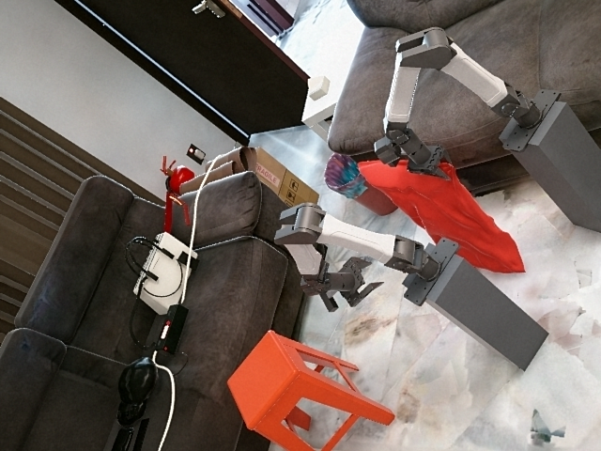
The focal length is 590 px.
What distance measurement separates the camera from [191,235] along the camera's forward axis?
268.5cm

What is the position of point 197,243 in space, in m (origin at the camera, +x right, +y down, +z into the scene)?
(-0.464, 0.083, 2.686)

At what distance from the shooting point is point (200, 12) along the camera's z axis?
9.751ft

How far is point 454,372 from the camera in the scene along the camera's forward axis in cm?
199.2

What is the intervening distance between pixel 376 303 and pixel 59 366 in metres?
1.325

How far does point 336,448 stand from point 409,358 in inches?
16.82

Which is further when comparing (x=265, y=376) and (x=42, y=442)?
(x=42, y=442)

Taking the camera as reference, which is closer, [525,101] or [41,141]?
[525,101]

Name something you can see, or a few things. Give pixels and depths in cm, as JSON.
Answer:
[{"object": "tissue box", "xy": [323, 85], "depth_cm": 263.3}, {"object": "red stool", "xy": [282, 368], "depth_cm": 189.6}, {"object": "white handbag", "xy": [164, 249], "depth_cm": 258.6}]

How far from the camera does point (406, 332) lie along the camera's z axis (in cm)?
222.9

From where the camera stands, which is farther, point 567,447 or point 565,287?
point 565,287

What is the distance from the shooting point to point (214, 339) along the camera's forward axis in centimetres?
227.4

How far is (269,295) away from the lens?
245.0 cm

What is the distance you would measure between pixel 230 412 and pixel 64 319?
0.829 meters

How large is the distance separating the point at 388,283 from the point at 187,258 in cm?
88.0

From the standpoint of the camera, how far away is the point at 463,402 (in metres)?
1.913

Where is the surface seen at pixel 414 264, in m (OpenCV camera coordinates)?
(0.301, 0.103, 1.567)

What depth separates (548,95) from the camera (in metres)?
1.635
